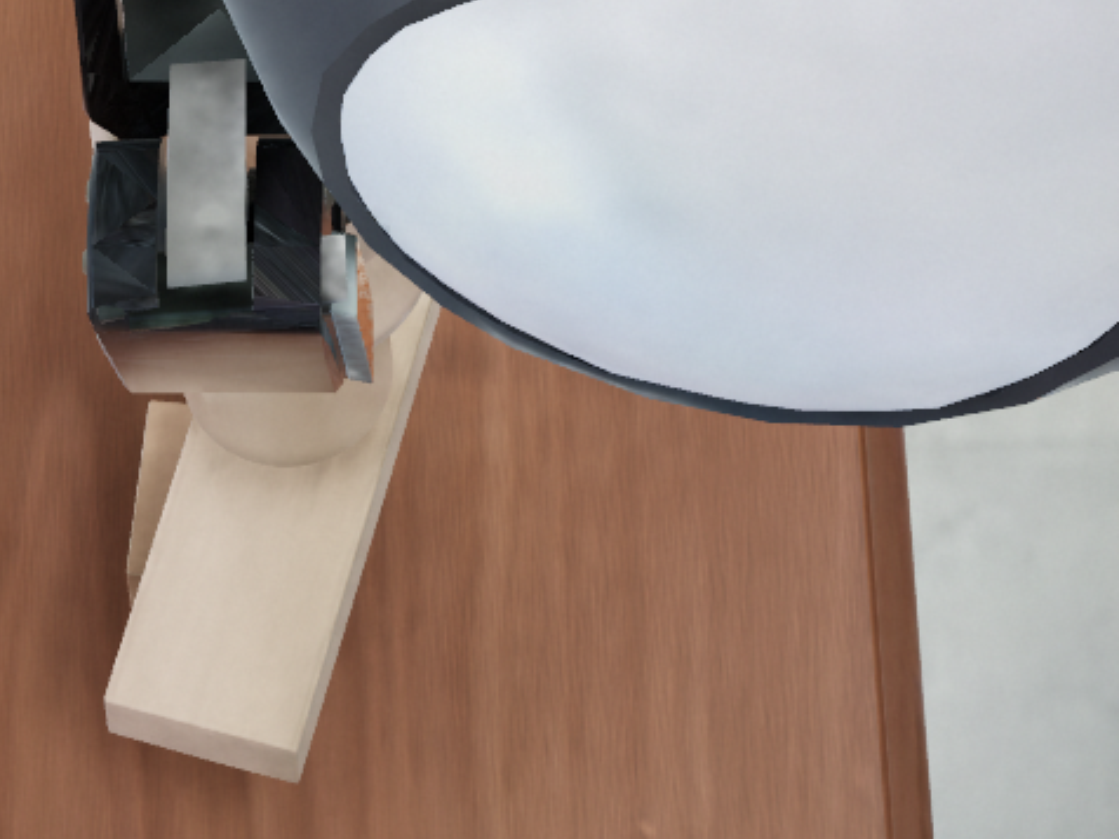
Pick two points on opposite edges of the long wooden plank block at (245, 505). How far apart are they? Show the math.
True size ≈ 3.1 cm
Opposite edges: (171, 483), (370, 543)
Size in pixels = √((370 − 171)² + (543 − 483)²) = 208 px
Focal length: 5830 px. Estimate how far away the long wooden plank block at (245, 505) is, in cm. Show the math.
Depth = focal length × true size / size in pixels = 5830 × 3.1 / 208 = 86.9 cm
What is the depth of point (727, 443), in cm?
90.3
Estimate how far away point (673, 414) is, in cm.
90.6
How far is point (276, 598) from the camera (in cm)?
84.7
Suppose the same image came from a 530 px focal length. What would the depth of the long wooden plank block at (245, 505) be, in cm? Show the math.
Depth = focal length × true size / size in pixels = 530 × 3.1 / 208 = 7.9 cm
